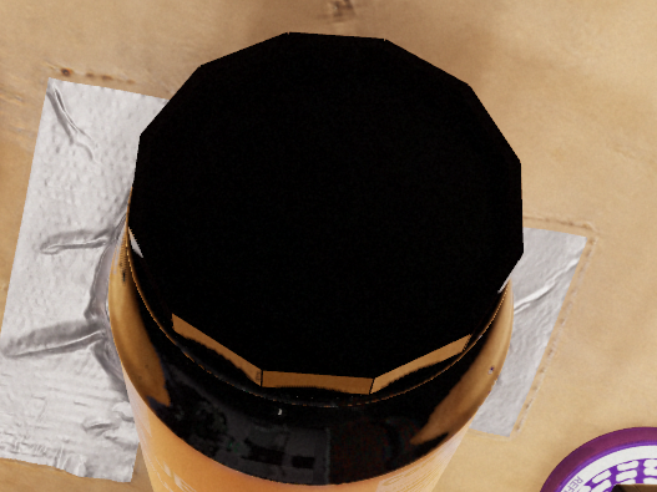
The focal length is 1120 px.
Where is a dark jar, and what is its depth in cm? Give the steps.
Position in the image: (352, 314)
Opposite edges: (108, 281), (510, 338)
Size in the image = √((510 - 108)² + (338 - 281)²) = 406 px
Actual size ≈ 6.7 cm
Distance from the camera = focal length × actual size / size in the image = 1120 × 6.7 / 406 = 18.5 cm
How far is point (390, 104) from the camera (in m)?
0.185
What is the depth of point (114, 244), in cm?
33.5
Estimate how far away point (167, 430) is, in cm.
19.0
